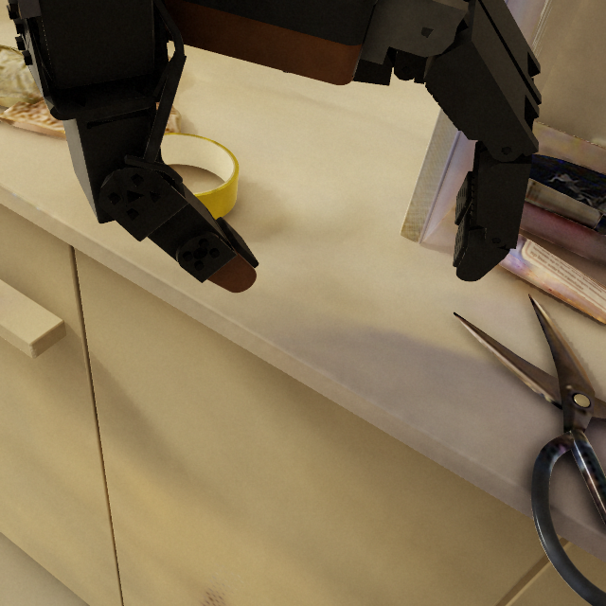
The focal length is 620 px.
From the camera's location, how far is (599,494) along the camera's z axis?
0.985 feet

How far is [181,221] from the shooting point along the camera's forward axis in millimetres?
237

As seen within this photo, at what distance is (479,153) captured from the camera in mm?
253

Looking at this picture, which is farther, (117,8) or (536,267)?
(536,267)

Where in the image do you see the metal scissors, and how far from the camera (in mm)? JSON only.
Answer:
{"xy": [565, 391], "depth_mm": 348}

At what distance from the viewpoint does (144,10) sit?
175 millimetres

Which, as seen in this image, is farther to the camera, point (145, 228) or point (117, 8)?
point (145, 228)

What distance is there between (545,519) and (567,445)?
0.049 metres

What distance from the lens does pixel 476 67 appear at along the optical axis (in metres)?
0.206

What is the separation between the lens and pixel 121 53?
7.22 inches

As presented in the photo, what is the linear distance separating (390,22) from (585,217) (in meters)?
0.314

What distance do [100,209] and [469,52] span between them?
5.28 inches

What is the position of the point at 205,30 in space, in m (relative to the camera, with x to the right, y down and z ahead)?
(-0.032, -0.091, 0.205)

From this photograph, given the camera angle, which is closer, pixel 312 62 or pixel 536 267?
pixel 312 62

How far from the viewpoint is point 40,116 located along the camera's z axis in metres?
0.470

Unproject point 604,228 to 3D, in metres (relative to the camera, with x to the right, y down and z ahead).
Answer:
(0.228, -0.056, 0.465)

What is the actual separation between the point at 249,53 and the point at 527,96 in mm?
106

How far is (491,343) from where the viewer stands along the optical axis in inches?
14.55
